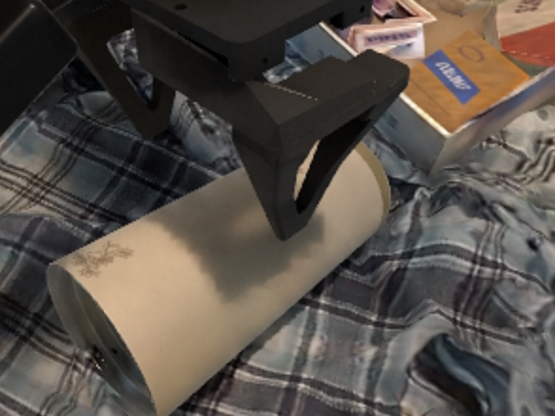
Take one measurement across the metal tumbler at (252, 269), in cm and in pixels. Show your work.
Physical span ~ 17.2 cm
Edges: (98, 347), (390, 201)
Span in pixels = sqrt((390 - 98)**2 + (347 - 201)**2) = 326 px
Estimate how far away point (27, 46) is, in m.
0.166
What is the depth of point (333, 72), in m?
0.204
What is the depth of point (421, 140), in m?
0.363
